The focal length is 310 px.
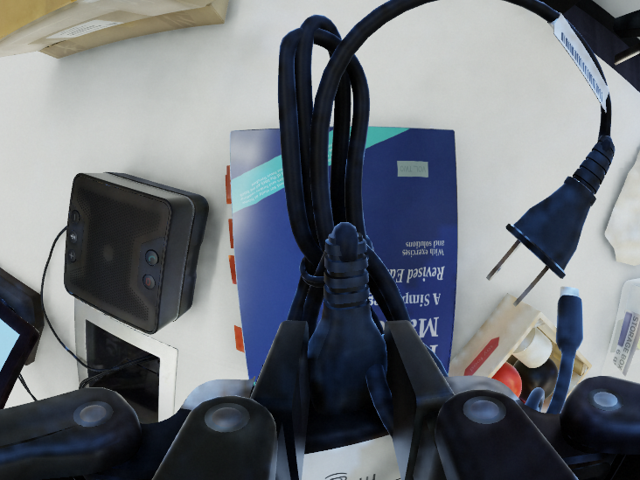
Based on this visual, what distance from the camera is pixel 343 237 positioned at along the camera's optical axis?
0.062 m

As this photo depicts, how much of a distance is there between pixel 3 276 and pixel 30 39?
34.2 cm

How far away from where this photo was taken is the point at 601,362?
0.298 m

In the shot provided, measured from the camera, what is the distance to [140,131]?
280 millimetres

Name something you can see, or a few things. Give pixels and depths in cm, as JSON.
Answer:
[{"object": "tablet screen", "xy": [6, 314], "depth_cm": 25.6}]

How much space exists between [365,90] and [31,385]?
65.8 cm

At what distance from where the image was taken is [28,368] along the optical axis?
1.102 ft

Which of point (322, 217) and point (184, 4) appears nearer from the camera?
point (322, 217)

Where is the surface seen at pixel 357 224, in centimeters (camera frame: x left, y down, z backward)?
(-1.0, -0.4, -8.8)

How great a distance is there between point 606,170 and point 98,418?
0.424ft

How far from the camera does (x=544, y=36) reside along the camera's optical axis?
246 mm

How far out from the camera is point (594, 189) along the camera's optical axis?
0.223ft

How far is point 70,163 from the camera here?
0.287 m

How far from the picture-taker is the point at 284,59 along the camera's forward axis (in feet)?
0.233

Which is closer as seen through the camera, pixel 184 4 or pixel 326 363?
pixel 326 363

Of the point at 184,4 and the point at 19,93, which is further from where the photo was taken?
the point at 19,93

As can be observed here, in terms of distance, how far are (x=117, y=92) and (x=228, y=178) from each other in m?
0.194

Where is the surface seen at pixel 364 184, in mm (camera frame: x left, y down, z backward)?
(-34, -43, -234)
